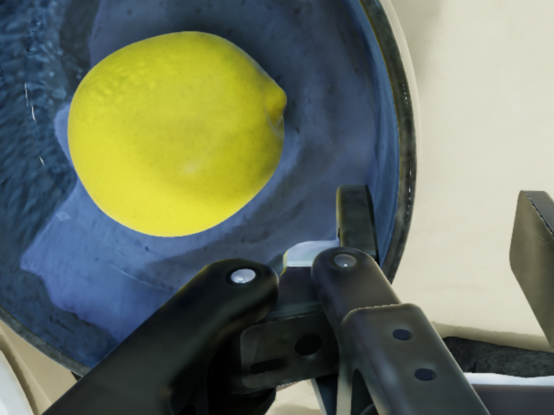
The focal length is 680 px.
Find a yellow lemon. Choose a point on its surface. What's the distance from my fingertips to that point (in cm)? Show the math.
Where the fingertips would meet: pixel (439, 219), depth ≈ 17.3 cm
Yellow lemon: pixel (167, 145), depth ≈ 19.5 cm
Forward = object depth - fingertip depth = 19.5 - 17.3 = 2.2 cm
Right of the fingertips ≈ -7.5 cm
Down from the fingertips ≈ -1.9 cm
Straight-line distance = sqrt(forward^2 + right^2 + down^2) = sqrt(2.2^2 + (-7.5)^2 + (-1.9)^2) = 8.0 cm
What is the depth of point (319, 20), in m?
0.23
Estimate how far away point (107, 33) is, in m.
0.25
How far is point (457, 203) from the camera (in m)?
0.25
